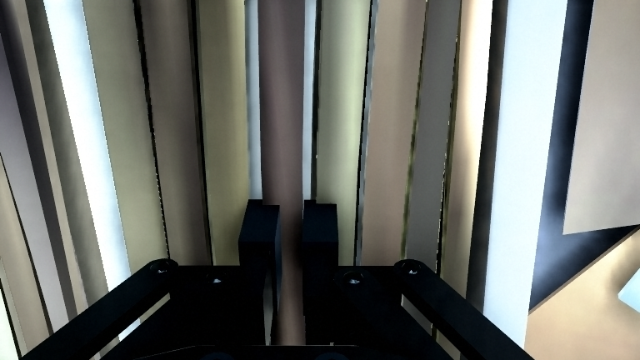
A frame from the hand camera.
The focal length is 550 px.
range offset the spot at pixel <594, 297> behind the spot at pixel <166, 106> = 15.1 cm
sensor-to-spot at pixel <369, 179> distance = 11.1 cm
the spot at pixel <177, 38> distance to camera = 10.1 cm
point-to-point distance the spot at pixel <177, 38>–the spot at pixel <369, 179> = 4.6 cm
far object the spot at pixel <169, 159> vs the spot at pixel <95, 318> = the spot at pixel <169, 159>
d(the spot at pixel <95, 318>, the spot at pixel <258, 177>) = 4.8 cm
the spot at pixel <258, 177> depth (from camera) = 12.1 cm
